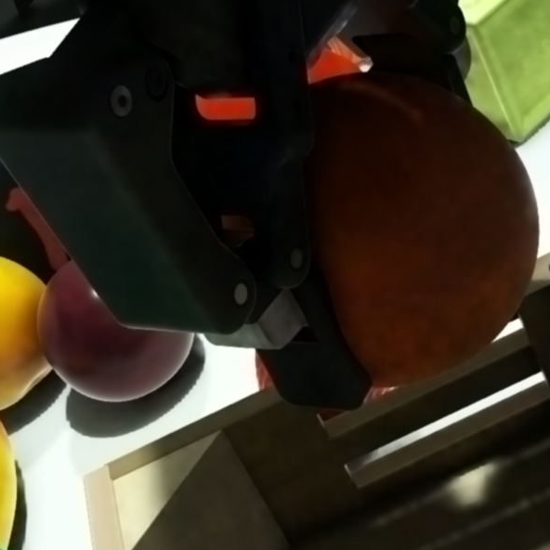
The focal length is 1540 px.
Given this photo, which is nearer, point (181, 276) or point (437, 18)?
point (181, 276)

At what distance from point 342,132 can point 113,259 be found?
0.209ft

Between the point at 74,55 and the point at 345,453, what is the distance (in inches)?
7.65

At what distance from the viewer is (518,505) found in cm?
41.8

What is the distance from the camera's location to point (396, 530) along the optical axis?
16.93 inches

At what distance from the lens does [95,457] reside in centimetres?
52.4

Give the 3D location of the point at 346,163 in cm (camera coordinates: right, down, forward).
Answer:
(1.4, -2.3, 31.4)

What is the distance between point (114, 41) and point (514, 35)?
308 mm

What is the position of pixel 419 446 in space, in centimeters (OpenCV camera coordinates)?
(4.1, 4.9, 44.1)

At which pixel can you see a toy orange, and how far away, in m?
(403, 176), 0.312 m

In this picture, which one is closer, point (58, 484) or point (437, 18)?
point (437, 18)

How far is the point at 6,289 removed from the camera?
1.794ft

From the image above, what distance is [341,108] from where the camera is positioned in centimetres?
32.3

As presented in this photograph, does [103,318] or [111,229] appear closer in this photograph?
[111,229]

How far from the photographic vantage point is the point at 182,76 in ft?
0.972

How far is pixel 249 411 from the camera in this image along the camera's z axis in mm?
418

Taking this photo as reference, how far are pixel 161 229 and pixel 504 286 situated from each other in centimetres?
8.9

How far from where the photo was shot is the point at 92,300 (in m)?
0.512
